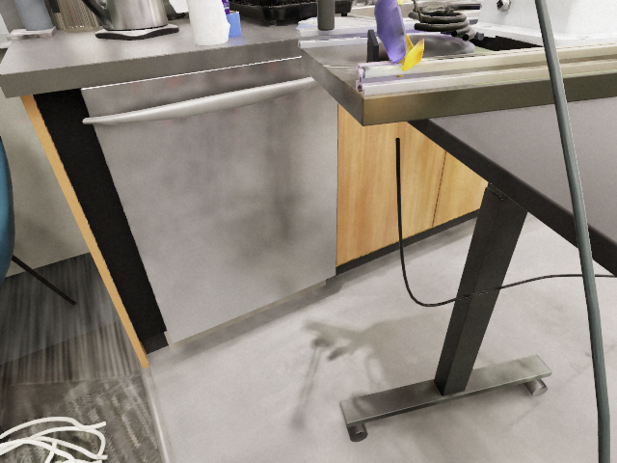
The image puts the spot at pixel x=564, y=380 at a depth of 1098 mm.
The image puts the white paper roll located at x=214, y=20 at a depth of 800 mm.
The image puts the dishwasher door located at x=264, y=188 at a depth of 1013 mm.
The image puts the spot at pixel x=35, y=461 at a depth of 962 mm.
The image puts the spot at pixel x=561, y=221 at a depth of 255 mm.
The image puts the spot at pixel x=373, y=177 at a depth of 1229 mm.
